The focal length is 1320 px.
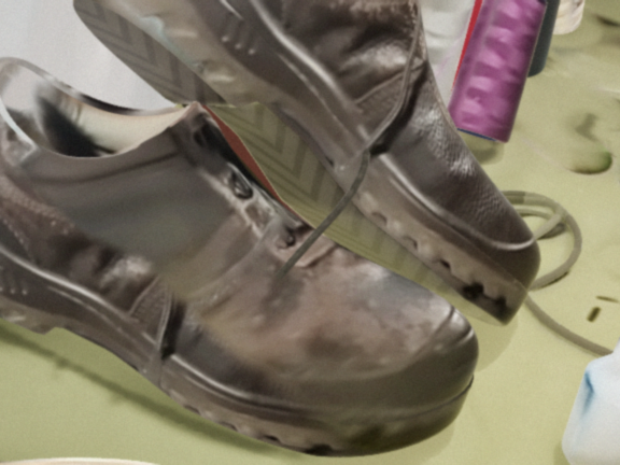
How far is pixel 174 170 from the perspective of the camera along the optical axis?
2.037 ft

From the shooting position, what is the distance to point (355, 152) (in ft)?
2.10

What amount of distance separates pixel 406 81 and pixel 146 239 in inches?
5.91

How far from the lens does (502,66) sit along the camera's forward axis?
86.5 centimetres

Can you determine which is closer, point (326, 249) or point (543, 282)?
point (326, 249)

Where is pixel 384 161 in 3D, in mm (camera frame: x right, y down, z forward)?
(37, -35, 648)

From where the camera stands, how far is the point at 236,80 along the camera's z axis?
0.61 metres

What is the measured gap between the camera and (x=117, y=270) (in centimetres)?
63.1

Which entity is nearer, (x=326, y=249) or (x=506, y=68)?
(x=326, y=249)

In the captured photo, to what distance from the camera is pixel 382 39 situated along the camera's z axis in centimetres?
64.3

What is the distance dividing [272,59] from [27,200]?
13.7cm

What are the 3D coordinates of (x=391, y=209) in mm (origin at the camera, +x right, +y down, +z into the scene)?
(40, -11, 647)

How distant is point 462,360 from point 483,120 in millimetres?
277

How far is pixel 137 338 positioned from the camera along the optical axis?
0.65 m

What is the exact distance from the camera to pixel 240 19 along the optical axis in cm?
60.1

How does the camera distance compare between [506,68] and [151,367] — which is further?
[506,68]

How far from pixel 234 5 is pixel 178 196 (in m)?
0.09

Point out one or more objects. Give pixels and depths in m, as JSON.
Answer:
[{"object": "shoelace", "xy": [574, 337], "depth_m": 0.739}, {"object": "purple thread cone", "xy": [498, 46], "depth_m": 0.865}]
